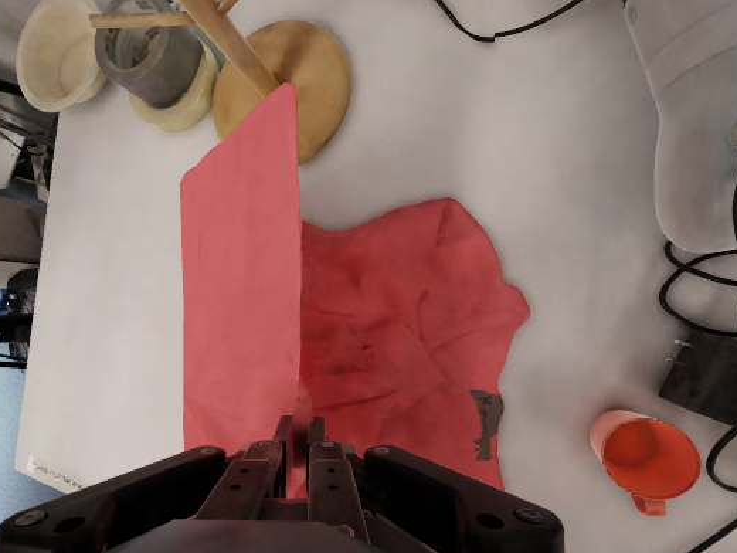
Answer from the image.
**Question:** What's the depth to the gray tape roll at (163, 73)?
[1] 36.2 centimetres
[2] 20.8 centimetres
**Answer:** 1

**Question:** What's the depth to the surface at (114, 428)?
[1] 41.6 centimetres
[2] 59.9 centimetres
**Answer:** 1

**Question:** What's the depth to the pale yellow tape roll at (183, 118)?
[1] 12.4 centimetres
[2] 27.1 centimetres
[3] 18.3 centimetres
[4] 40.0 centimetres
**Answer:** 4

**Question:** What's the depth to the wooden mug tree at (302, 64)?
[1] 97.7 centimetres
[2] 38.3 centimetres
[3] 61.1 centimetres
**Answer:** 2

